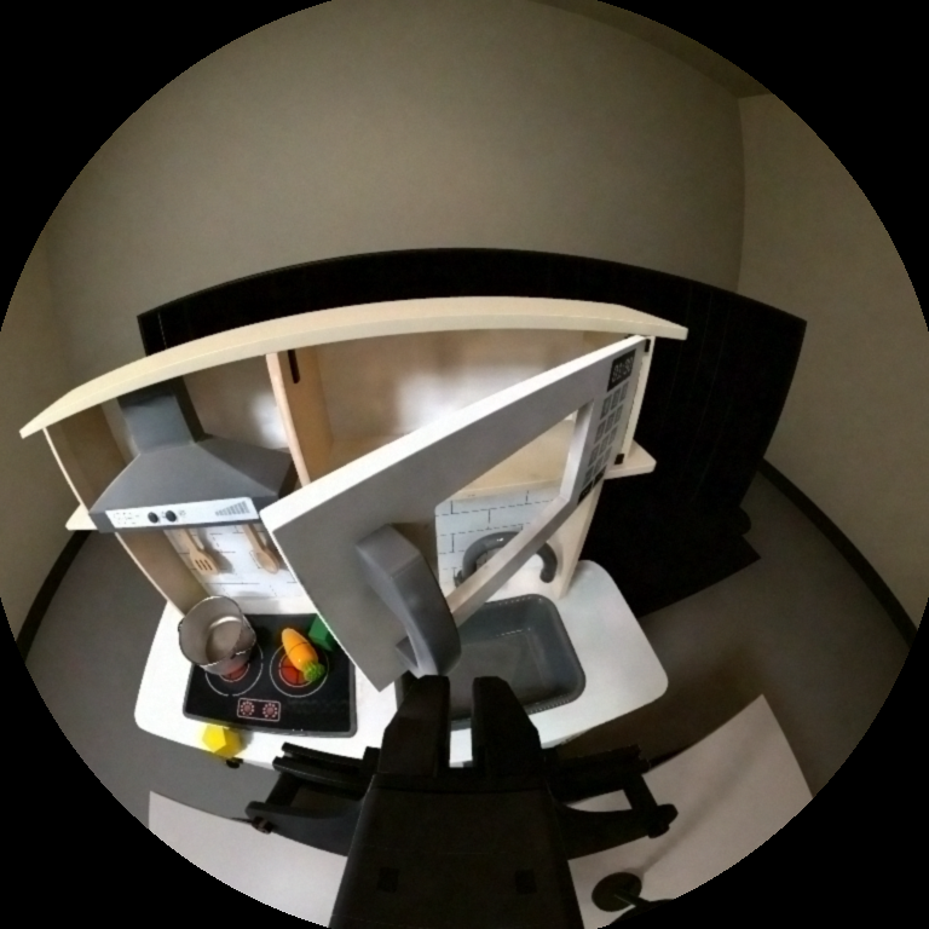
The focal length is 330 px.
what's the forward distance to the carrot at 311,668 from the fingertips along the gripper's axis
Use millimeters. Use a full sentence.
The forward offset of the carrot at 311,668 from the gripper's fingertips along the gripper's axis is 226 mm.
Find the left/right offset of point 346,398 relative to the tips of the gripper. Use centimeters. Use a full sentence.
To line the gripper up with point 346,398, it needs to move 11.6 cm to the left.
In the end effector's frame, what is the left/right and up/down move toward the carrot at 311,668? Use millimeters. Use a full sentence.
The in-plane displacement from the gripper axis to the carrot at 311,668 amounts to 189 mm to the left and 176 mm down.
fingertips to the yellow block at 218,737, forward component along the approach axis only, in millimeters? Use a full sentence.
Measured along the approach axis, the fingertips are short of the yellow block at 218,737 by 117 mm.
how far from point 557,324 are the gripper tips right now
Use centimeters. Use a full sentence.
Measured at the fingertips, my distance to point 557,324 is 22.1 cm.
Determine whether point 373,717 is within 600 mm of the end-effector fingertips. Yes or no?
Yes
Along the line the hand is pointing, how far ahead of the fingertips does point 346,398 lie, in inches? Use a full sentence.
Along the gripper's pointing direction, point 346,398 lies ahead of the fingertips by 8.6 in.
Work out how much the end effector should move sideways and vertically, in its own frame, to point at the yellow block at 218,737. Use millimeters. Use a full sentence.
The sideways and vertical offset from the gripper's axis to the yellow block at 218,737 is 293 mm to the left and 247 mm down.
